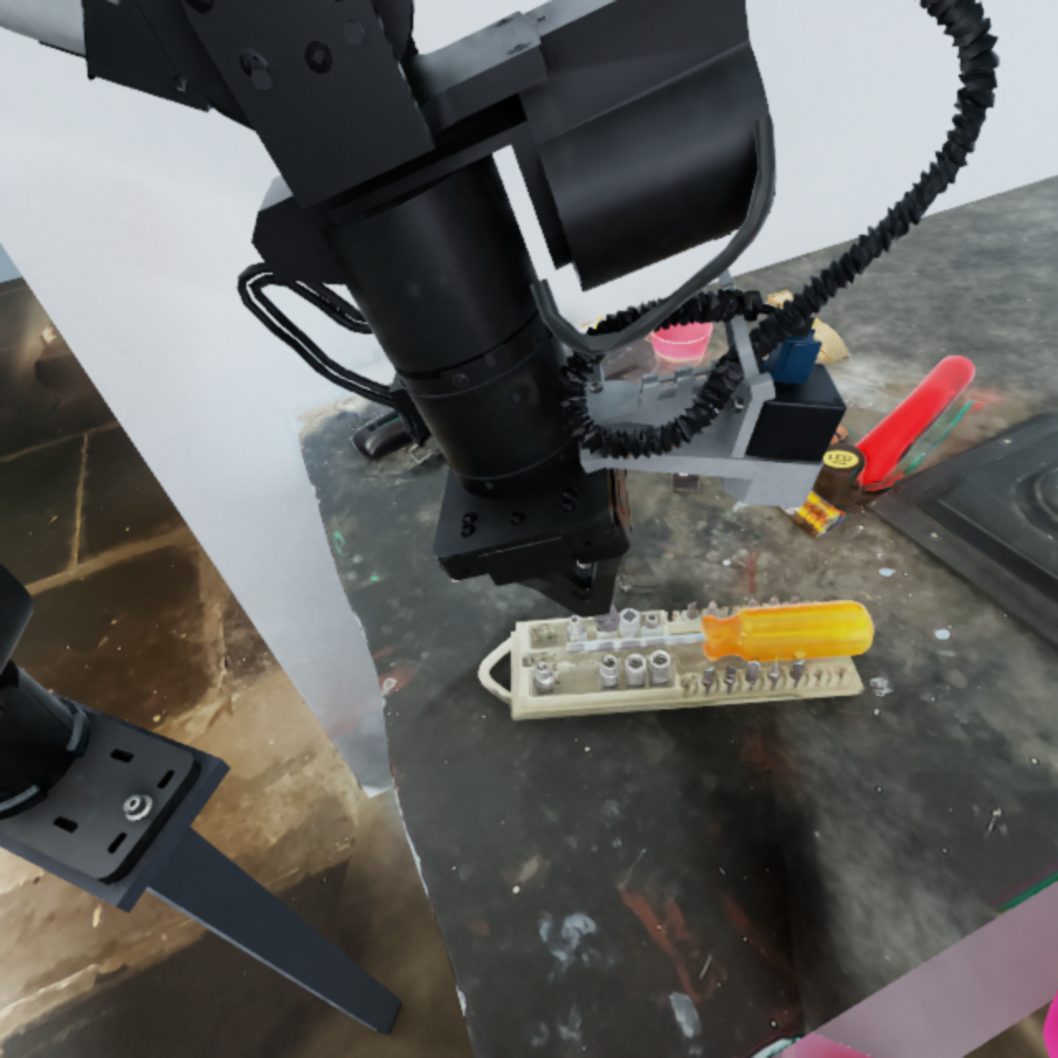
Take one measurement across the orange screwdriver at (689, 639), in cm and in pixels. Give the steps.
Actual size ≈ 16.5 cm
Opposite edges: (567, 648), (872, 626)
Apparent size = √((872 − 567)² + (648 − 626)²) = 306 px
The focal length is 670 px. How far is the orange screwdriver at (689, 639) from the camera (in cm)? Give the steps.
Distance from the camera = focal length × actual size / apparent size = 670 × 16.5 / 306 = 36.1 cm
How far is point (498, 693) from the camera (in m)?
0.388
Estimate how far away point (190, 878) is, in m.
0.495
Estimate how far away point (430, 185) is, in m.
0.177
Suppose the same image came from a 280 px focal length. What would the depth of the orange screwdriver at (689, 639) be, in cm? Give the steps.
Distance from the camera = focal length × actual size / apparent size = 280 × 16.5 / 306 = 15.1 cm
